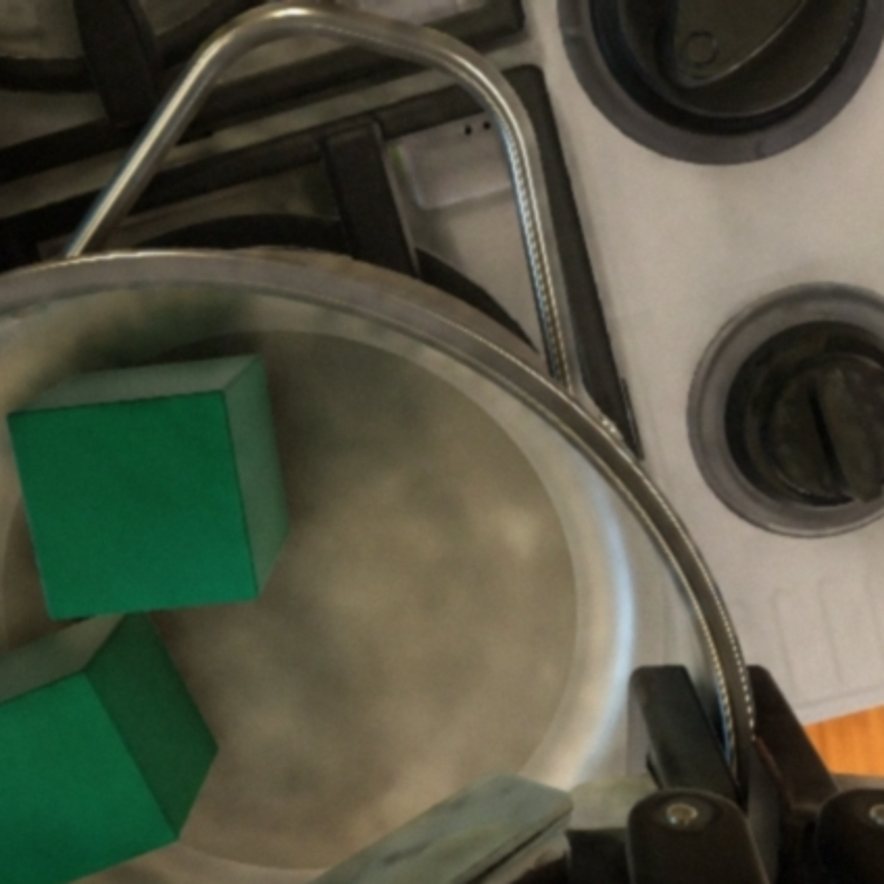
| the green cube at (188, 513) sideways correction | 2.7 inches to the left. |
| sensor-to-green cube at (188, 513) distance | 6.7 inches. |
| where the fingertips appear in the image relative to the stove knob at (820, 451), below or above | Below. |
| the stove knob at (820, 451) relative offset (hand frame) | 1.4 inches to the right, then 0.8 inches up, then 2.9 inches forward. |
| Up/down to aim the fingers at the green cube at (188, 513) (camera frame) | Up. |
